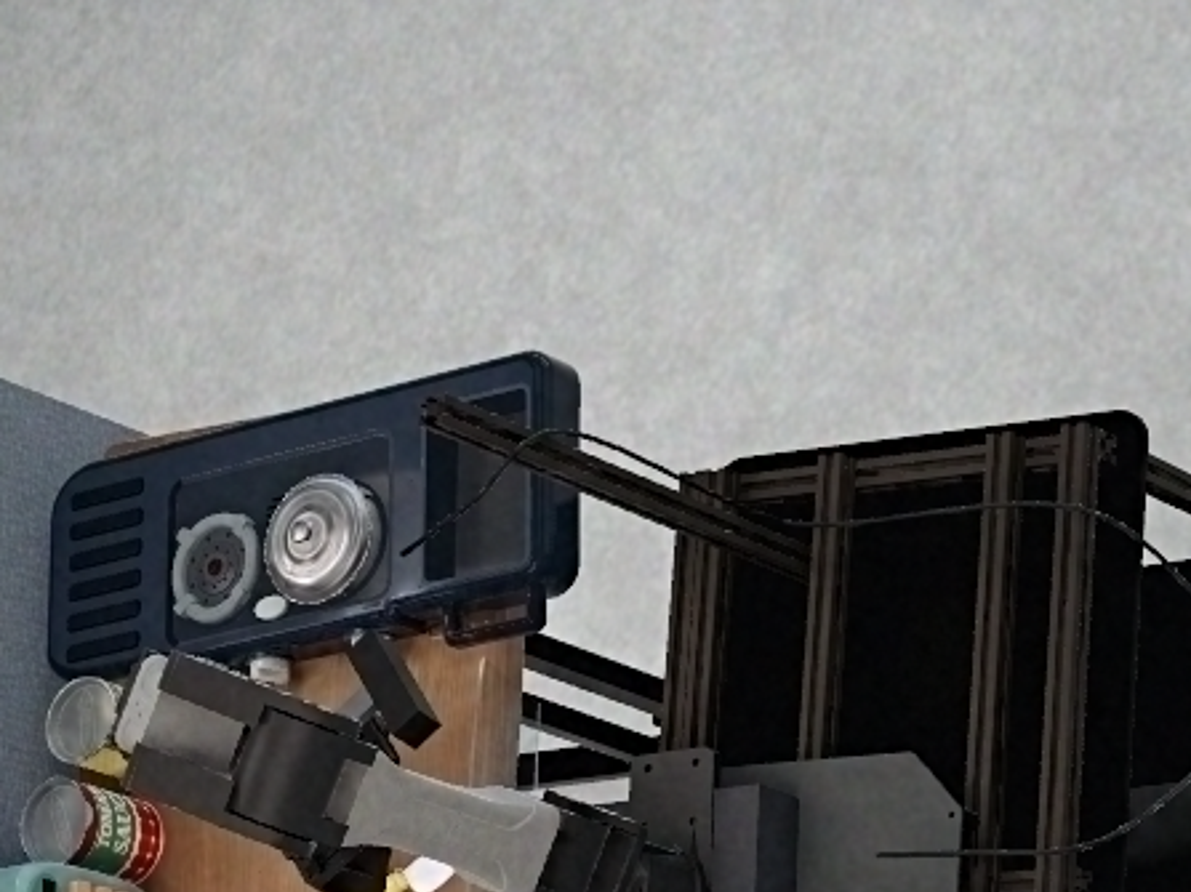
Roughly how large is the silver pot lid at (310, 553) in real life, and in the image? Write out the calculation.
Actual span ≈ 9.4 cm
Edge pixels: (288, 598), (348, 479)
Span in the image = √((348 - 288)² + (598 - 479)²) = 133 px
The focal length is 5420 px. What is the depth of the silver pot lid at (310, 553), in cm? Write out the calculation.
Depth = focal length · actual span / span in the image = 5420 · 9.4 / 133 = 383.1 cm
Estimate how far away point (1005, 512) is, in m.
3.605
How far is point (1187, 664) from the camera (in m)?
3.768
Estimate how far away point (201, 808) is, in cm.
330.2
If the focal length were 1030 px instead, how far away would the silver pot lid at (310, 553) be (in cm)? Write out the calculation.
Depth = focal length · actual span / span in the image = 1030 · 9.4 / 133 = 72.8 cm
